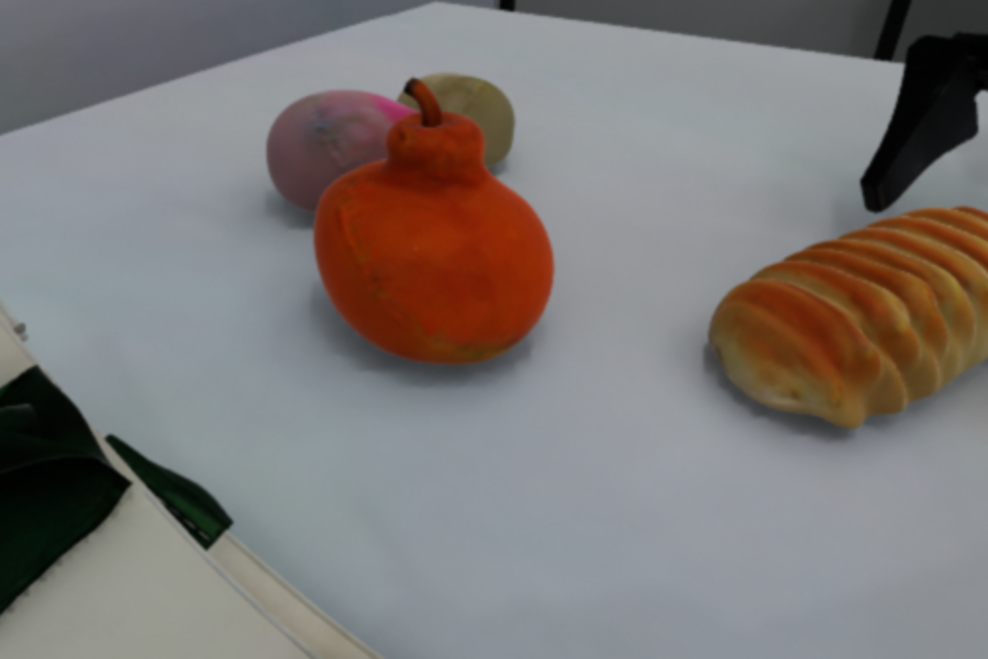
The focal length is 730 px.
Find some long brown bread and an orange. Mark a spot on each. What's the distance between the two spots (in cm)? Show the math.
Long brown bread: at (843, 355), depth ~ 22.3 cm
Orange: at (453, 285), depth ~ 23.1 cm
Gap in the image plane ~ 12.0 cm
Depth gap = 23.1 - 22.3 = 0.8 cm
Total distance = sqrt(gap in the image plane**2 + depth gap**2) = sqrt(12.0**2 + 0.8**2) = 12.0 cm
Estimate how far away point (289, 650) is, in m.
0.131
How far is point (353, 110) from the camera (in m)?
0.330
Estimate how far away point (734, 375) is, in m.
0.242
